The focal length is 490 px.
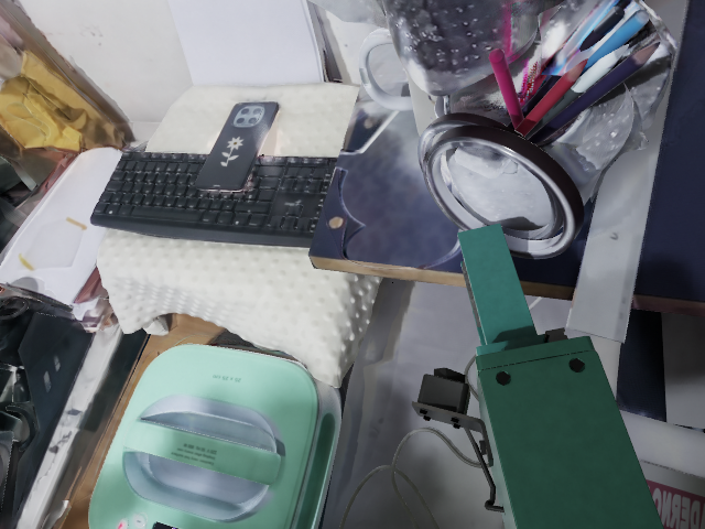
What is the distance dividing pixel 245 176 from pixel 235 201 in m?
0.035

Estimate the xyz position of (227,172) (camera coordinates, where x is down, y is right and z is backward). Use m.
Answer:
(-0.126, -0.171, -0.671)

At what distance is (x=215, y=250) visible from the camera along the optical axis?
25.57 inches

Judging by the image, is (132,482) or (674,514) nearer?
(674,514)

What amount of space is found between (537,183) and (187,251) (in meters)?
0.508

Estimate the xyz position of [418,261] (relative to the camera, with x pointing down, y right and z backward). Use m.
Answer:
(-0.002, 0.047, -0.351)

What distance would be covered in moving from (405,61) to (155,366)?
527mm

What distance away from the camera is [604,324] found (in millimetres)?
297

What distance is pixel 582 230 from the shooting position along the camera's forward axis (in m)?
0.331

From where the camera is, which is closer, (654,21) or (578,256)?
(654,21)

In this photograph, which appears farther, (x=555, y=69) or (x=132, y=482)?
(x=132, y=482)

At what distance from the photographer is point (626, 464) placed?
0.162m

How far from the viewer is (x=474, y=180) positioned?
0.911 feet

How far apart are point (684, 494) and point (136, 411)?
2.093ft

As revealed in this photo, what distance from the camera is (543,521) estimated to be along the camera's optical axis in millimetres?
160

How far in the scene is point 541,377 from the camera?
0.593ft

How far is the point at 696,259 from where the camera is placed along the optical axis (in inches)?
11.96

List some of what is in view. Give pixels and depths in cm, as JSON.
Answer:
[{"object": "black phone", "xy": [249, 118], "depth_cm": 72.2}, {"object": "dark brown tape roll", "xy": [533, 160], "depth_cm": 22.3}]
